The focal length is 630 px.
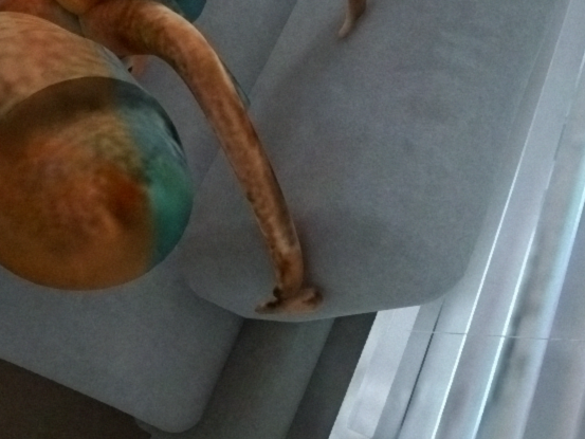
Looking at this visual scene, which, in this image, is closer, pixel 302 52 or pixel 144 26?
pixel 144 26

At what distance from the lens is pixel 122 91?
50.9cm

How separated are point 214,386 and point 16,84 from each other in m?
0.467

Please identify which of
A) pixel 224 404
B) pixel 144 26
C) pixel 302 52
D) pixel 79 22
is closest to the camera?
pixel 144 26

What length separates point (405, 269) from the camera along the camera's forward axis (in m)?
0.523

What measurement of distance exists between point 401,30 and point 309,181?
0.173 meters

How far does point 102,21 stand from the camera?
574 millimetres

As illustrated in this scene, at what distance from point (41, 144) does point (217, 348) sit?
0.405 meters

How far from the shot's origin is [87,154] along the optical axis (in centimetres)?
45.5

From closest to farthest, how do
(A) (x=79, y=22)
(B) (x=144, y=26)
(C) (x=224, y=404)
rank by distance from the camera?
1. (B) (x=144, y=26)
2. (A) (x=79, y=22)
3. (C) (x=224, y=404)

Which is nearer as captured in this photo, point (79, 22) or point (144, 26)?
point (144, 26)

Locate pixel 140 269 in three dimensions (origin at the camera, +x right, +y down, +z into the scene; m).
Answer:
(-0.112, 0.037, 0.489)

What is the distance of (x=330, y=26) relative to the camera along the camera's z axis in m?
0.695

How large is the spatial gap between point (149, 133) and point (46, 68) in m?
0.084

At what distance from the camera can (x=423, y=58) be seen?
56.9 centimetres

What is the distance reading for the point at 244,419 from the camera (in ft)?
2.388

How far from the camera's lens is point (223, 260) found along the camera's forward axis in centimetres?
67.5

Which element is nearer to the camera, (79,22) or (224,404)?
(79,22)

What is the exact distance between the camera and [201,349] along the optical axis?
0.791m

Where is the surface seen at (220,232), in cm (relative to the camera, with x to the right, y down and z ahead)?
(-7.4, 1.3, 67.9)

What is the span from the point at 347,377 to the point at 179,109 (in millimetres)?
388

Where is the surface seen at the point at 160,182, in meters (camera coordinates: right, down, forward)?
(-0.095, -0.028, 0.474)

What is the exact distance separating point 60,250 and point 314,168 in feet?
0.782
